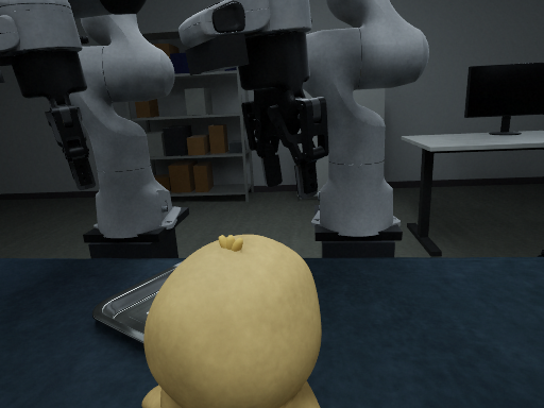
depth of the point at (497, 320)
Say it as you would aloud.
Four hundred fifty-eight millimetres.
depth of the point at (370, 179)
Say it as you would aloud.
Seven hundred twelve millimetres.
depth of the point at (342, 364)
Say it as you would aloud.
Three hundred ninety-five millimetres.
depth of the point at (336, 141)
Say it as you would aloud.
Seven hundred thirteen millimetres.
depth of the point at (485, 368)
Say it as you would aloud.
Three hundred eighty-one millimetres.
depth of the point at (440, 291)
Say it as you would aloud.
Five hundred thirty-one millimetres.
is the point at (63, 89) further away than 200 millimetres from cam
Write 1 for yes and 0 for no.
1
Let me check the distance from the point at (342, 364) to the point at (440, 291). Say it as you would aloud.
Two hundred twenty millimetres.
